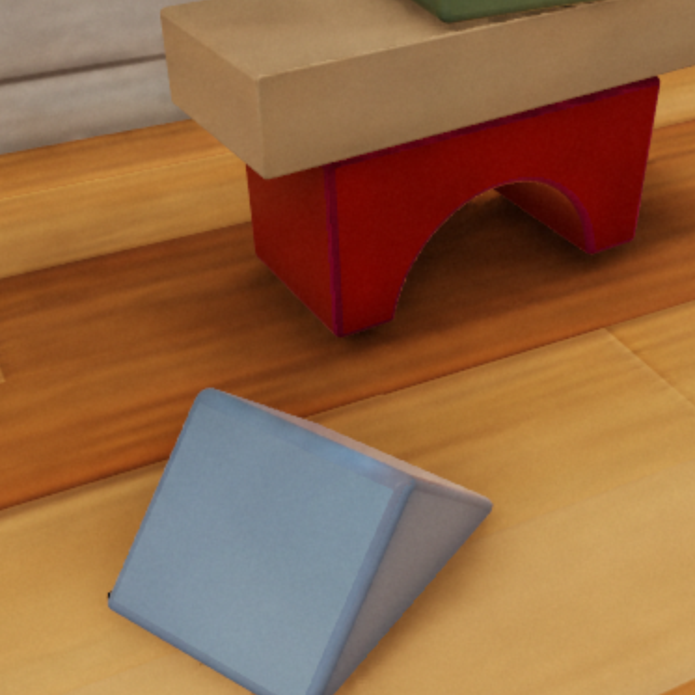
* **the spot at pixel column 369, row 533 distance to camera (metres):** 0.108
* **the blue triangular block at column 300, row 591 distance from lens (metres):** 0.109
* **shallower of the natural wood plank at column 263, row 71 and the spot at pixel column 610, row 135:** natural wood plank at column 263, row 71
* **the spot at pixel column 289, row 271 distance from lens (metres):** 0.168
